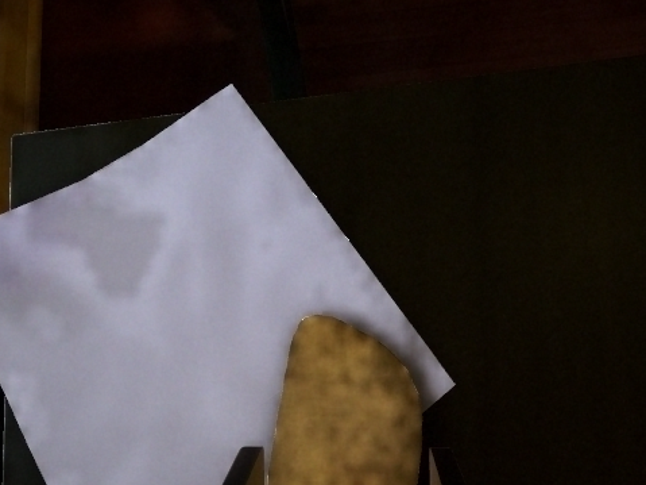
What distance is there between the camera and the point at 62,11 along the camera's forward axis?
1102 mm

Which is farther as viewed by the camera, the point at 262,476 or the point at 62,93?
the point at 62,93

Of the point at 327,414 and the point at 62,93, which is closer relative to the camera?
the point at 327,414

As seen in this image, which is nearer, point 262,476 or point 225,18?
point 262,476

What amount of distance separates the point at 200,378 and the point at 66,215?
99mm

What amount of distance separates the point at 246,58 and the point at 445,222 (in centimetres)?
98.1

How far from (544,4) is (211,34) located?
841mm

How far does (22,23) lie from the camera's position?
105.6 cm

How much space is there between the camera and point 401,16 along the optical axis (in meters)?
1.030

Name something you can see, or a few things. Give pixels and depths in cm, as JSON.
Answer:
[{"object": "white paper", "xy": [170, 360], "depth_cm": 20.0}]

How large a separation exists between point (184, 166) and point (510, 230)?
0.162m

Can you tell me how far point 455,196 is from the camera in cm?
20.4

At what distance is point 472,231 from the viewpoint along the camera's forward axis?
200 millimetres

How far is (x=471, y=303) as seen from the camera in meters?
0.195

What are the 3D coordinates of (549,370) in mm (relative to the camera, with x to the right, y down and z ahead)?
(103, 58, 188)

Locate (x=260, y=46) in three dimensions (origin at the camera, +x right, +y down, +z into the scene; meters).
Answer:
(-0.150, -0.484, 1.046)

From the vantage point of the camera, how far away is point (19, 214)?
0.209m

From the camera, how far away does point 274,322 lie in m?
0.199
